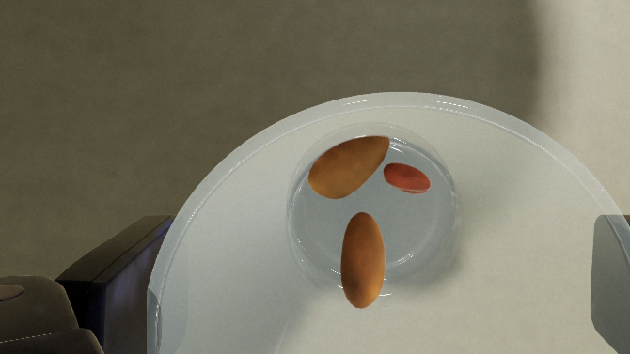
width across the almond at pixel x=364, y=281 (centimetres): 1
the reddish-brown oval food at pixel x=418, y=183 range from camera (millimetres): 139
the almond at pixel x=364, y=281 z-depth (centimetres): 14
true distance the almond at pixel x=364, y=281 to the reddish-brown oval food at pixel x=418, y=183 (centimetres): 3
